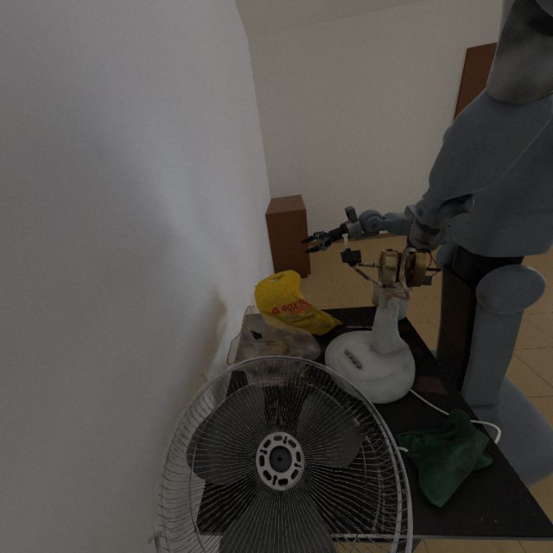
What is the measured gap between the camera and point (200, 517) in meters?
0.409

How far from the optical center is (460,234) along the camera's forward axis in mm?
670

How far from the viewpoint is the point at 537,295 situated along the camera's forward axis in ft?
1.925

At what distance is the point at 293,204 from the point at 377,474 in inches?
94.68

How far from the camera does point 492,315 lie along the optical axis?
667mm

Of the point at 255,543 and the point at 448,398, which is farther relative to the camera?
the point at 448,398

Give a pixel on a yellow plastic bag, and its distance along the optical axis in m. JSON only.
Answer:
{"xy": [282, 301], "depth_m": 0.777}

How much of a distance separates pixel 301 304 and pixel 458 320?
55.0 cm

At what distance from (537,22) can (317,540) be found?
2.314 ft

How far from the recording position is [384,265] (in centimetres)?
48.7

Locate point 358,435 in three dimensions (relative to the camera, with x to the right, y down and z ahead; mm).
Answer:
(166, 323, 457)

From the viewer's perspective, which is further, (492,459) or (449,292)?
(449,292)

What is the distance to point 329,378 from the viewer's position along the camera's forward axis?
2.033 feet

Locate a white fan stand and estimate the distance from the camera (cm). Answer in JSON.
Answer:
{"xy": [380, 371], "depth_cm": 57.4}

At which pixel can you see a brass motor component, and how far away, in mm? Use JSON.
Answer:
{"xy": [417, 261], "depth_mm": 461}

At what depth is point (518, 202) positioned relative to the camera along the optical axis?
0.512 m

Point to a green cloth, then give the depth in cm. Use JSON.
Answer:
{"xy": [442, 454], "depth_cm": 39.9}

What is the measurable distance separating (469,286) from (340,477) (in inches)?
24.61

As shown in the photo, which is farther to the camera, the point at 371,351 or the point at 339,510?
the point at 371,351

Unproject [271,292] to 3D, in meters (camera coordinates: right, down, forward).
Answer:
(-0.018, 0.059, 0.827)

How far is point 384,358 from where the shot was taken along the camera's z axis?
60.5cm

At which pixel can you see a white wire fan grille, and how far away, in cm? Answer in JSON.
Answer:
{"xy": [285, 476], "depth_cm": 40.7}
